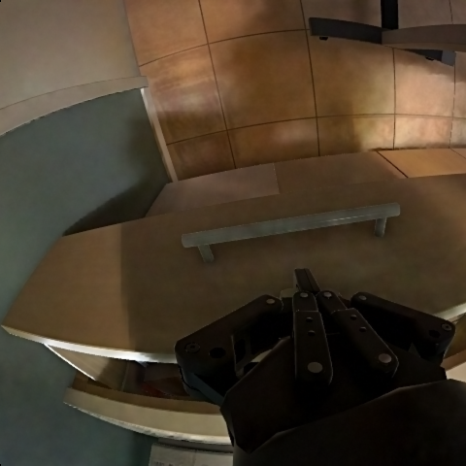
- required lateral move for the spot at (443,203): Right.
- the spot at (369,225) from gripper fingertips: 4.1 in.
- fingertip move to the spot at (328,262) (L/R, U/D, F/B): Right by 1.1 in, then up by 0.1 in, then forward by 1.0 in.
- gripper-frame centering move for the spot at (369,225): Right by 3.1 in, then up by 1.1 in.
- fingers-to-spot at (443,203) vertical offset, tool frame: Up by 2.1 in.
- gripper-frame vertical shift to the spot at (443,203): Up by 2.1 in.
